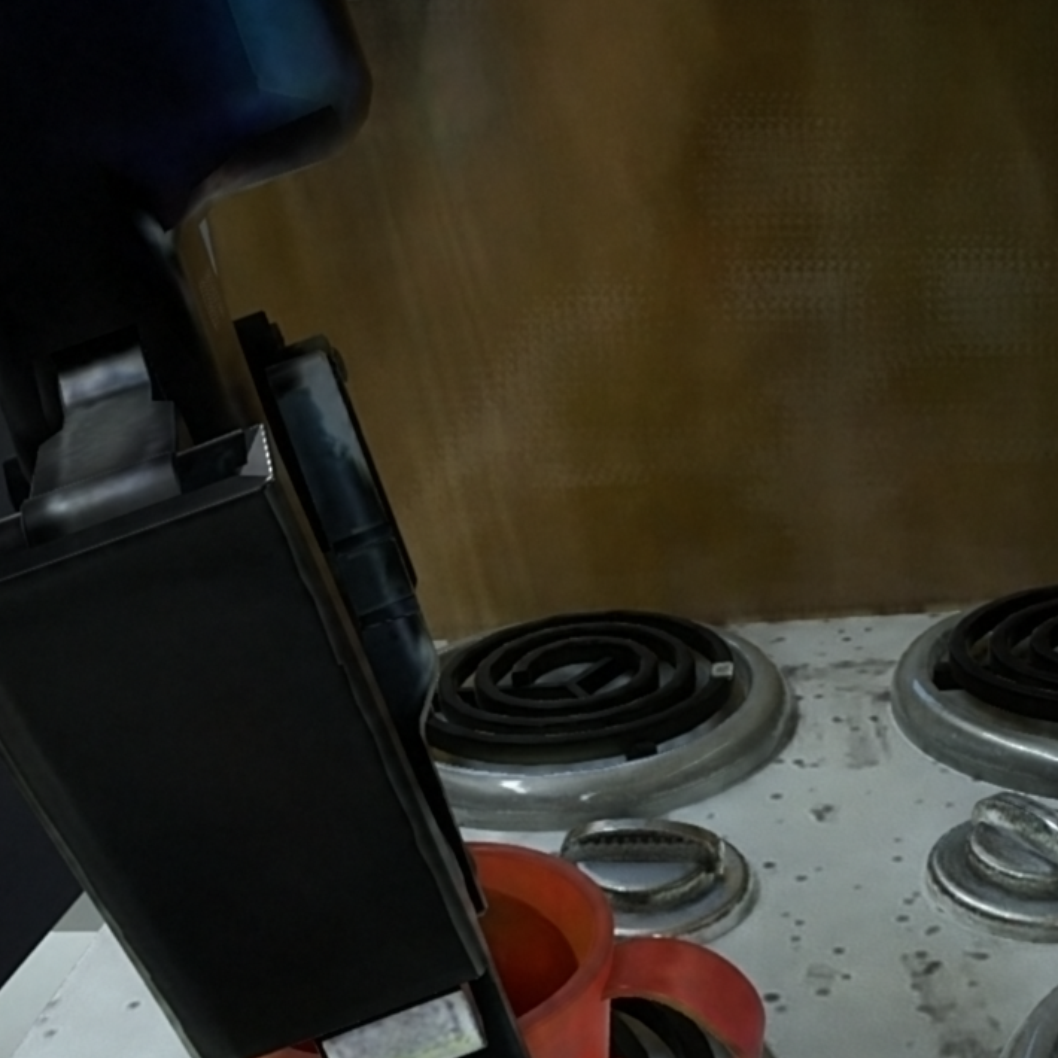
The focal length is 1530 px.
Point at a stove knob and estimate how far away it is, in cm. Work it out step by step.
Pixel: (1020, 862)
Opposite edges: (1025, 899), (1055, 809)
Span in pixels = sqrt((1055 - 1025)**2 + (899 - 809)**2) = 95 px
Physical span ~ 2.3 cm
Distance = focal length * physical span / span in pixels = 1530 * 2.3 / 95 = 37.0 cm
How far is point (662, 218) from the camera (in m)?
0.48
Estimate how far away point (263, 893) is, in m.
0.14
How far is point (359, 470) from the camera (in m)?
0.17
